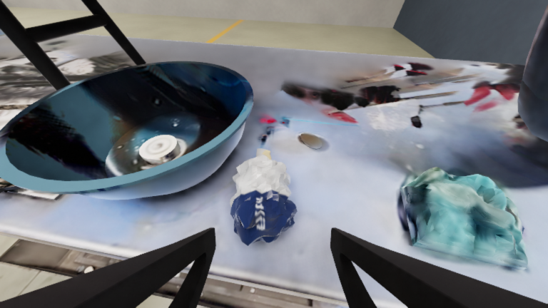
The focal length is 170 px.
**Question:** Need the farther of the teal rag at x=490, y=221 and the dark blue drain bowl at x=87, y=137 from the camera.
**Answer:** The dark blue drain bowl.

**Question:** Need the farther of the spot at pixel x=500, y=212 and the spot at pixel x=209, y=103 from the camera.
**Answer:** The spot at pixel x=209, y=103.

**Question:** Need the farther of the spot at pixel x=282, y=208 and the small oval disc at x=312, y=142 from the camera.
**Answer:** The small oval disc at x=312, y=142.

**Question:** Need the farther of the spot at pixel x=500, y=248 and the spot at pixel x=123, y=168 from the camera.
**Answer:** The spot at pixel x=123, y=168.

